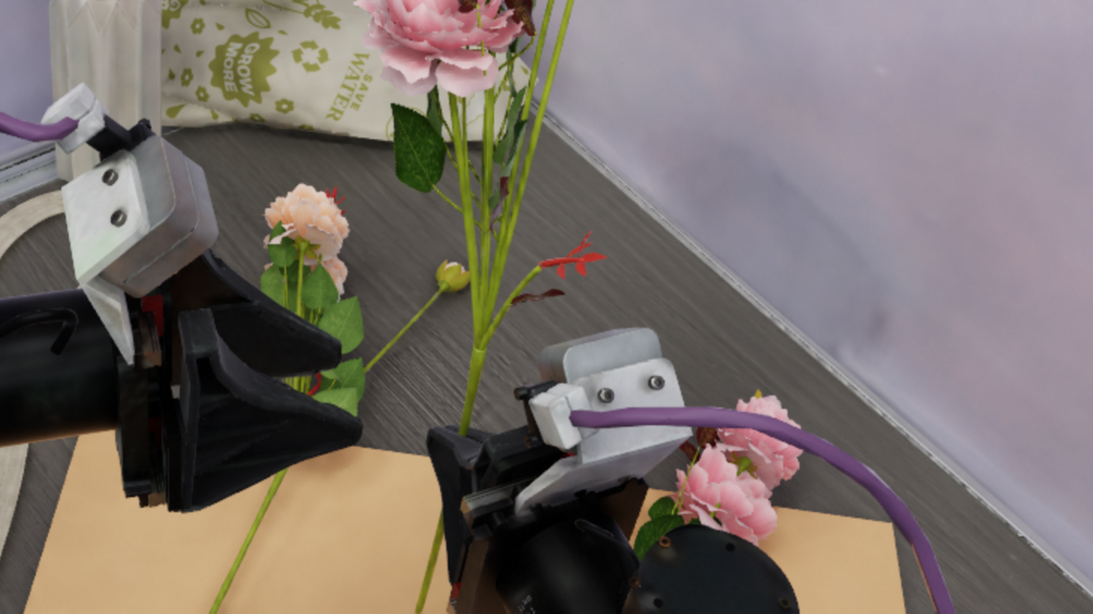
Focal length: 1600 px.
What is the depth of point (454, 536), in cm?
71.4
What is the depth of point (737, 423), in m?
0.540
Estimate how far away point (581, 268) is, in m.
0.611
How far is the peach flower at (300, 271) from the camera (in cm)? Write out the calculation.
Actual span ~ 6.4 cm
Edges: (260, 277), (344, 265)
Apparent span = sqrt((344 - 260)**2 + (277 - 265)**2) = 85 px
Depth = focal length * actual span / apparent span = 1600 * 6.4 / 85 = 120.5 cm
